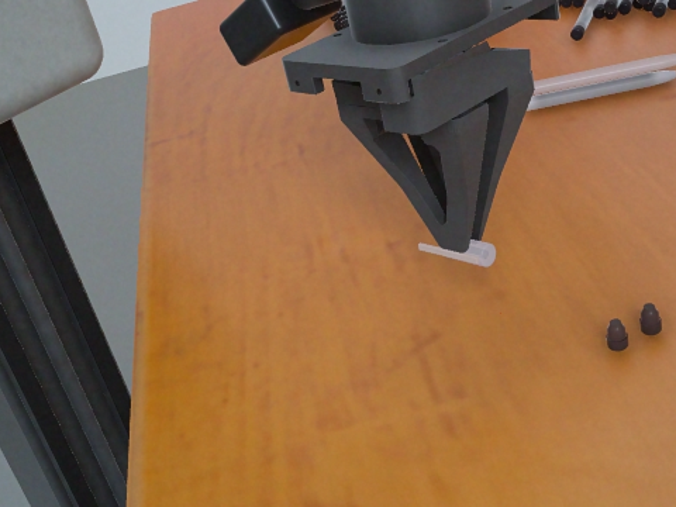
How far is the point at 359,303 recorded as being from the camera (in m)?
0.529

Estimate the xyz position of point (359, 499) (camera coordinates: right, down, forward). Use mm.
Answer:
(9, 96, 409)

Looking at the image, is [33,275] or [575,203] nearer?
[575,203]

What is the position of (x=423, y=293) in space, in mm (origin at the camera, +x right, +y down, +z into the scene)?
(42, 20, 523)

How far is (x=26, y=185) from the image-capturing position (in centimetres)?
83.3

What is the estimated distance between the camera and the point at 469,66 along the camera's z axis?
399mm

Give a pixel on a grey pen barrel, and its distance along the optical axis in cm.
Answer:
(571, 93), 66.7 cm

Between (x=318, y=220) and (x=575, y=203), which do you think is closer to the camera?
(x=575, y=203)

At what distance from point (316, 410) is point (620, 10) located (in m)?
0.459

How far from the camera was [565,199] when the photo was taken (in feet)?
1.869

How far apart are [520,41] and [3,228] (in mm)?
424

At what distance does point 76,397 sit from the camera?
2.983ft

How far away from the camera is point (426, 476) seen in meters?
0.411

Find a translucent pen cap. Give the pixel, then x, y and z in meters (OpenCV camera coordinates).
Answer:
(485, 257), at (0.063, 0.002, 0.452)

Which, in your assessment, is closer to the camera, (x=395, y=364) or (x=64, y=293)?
(x=395, y=364)

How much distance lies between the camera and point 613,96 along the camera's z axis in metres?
0.666

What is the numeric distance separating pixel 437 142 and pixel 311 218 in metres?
0.217

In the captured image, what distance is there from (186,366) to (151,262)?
12.0cm

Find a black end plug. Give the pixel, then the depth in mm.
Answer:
(617,327), 443 mm

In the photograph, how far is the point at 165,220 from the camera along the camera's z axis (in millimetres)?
664
